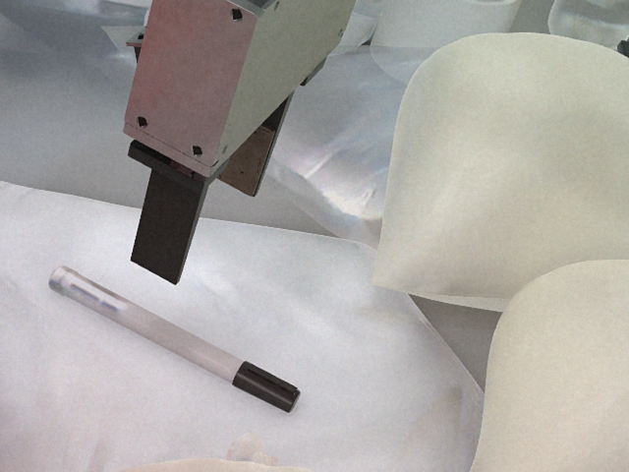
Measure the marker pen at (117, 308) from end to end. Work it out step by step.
Physical size ≈ 11.6 cm
Endpoints: (51, 274), (237, 371)
Size in pixels = √((237 - 51)² + (371 - 274)²) = 210 px
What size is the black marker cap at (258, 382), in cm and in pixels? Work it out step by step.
Physical size ≈ 3.6 cm
Endpoints: (236, 371), (296, 401)
Size in pixels = √((296 - 236)² + (401 - 371)²) = 67 px
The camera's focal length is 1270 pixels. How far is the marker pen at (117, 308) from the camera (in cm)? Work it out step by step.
Distance = focal length × physical size / size in pixels = 1270 × 11.6 / 210 = 70.2 cm
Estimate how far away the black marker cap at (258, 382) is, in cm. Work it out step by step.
Distance = focal length × physical size / size in pixels = 1270 × 3.6 / 67 = 68.2 cm
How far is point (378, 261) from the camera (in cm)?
74.8
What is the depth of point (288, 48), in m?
0.55
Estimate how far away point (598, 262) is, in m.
0.72
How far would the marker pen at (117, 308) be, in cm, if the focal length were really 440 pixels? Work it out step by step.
Distance = focal length × physical size / size in pixels = 440 × 11.6 / 210 = 24.3 cm
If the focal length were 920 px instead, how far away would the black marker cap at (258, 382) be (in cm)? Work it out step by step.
Distance = focal length × physical size / size in pixels = 920 × 3.6 / 67 = 49.4 cm
